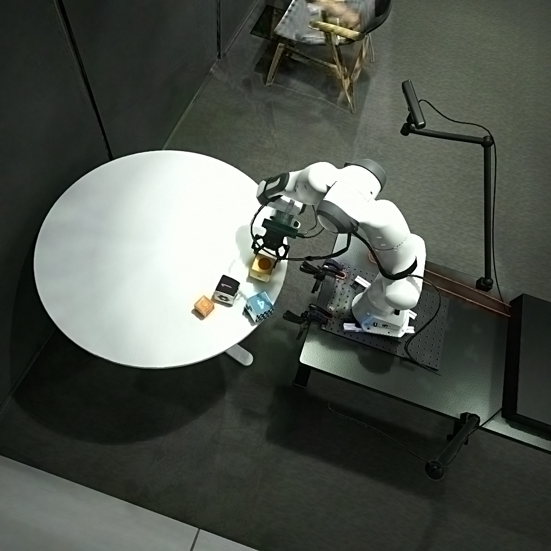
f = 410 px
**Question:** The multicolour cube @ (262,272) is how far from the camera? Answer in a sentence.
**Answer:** The distance from the camera to the multicolour cube @ (262,272) is 157 cm.

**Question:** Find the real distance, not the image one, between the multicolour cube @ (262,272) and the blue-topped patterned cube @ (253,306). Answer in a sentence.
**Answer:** Going straight from the multicolour cube @ (262,272) to the blue-topped patterned cube @ (253,306) covers 14 cm.

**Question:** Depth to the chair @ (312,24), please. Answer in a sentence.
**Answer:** The distance between the lens and the chair @ (312,24) is 273 cm.

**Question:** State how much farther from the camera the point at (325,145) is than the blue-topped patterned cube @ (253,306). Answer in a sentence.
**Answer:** The extra depth of the point at (325,145) over the blue-topped patterned cube @ (253,306) is 151 cm.

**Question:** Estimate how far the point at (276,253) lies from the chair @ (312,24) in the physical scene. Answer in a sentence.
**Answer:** The estimated distance from the point at (276,253) to the chair @ (312,24) is 197 cm.

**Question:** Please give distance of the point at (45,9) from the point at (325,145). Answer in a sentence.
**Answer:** The point at (45,9) and the point at (325,145) are 199 cm apart.

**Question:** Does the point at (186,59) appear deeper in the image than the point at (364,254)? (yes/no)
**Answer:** Yes.

